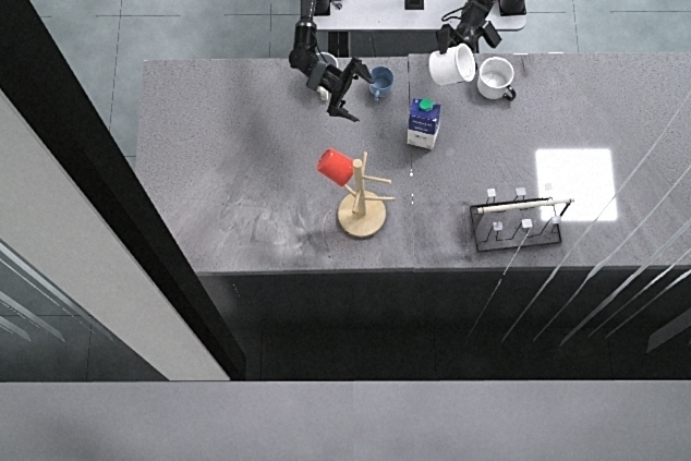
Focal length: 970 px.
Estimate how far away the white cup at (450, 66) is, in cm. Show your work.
Actual size ≈ 12.3 cm
Edges: (430, 72), (474, 60)
Size in pixels = √((474 − 430)² + (72 − 60)²) = 46 px
Depth = focal length × actual size ÷ size in pixels = 970 × 12.3 ÷ 46 = 259.4 cm
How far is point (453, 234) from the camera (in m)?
2.624
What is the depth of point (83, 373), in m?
3.353
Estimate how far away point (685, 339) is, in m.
3.364
